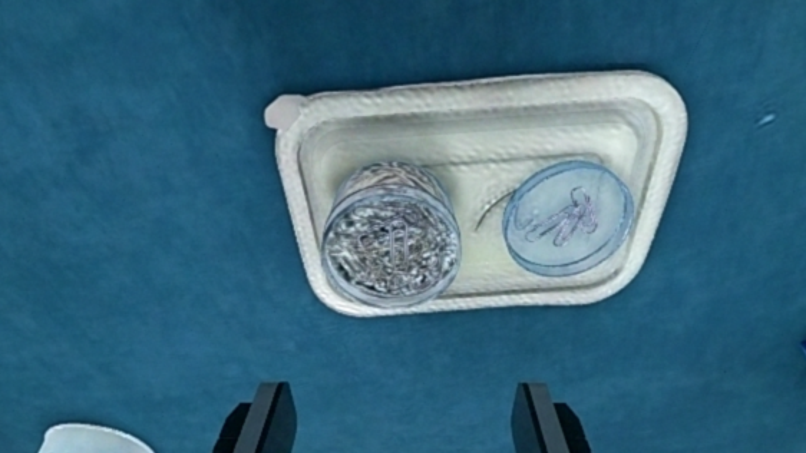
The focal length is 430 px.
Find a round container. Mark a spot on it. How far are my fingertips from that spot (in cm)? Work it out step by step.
Where the fingertips would meet: at (403, 404), depth ≈ 12.5 cm
Round container: at (410, 175), depth ≈ 18.3 cm
Forward = object depth - fingertip depth = 18.3 - 12.5 = 5.8 cm
Right of the fingertips ≈ 0.2 cm
Down from the fingertips ≈ -7.9 cm
Straight-line distance = √(forward² + right² + down²) = √(5.8² + 0.2² + (-7.9)²) = 9.8 cm
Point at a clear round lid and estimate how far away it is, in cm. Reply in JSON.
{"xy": [542, 191], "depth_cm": 20.5}
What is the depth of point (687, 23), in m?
0.171
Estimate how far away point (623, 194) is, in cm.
20.6
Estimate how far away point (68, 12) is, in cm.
16.4
